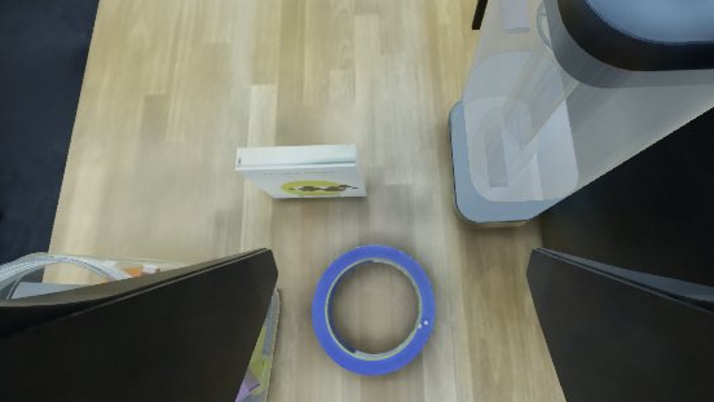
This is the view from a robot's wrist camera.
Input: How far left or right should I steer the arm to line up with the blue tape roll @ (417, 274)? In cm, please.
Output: right: 1.0 cm
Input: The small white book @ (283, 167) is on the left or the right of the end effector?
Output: left
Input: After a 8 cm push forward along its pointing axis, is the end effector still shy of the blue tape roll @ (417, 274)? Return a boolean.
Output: true
